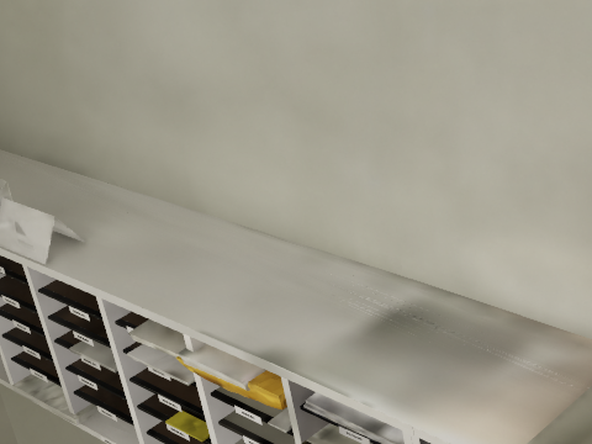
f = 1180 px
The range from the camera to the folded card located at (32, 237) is 2.32 meters.
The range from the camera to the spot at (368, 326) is 1.88 meters.
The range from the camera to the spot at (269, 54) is 2.00 meters.
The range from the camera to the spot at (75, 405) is 2.49 meters.
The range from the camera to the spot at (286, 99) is 2.02 meters.
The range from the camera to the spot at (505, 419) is 1.62 meters.
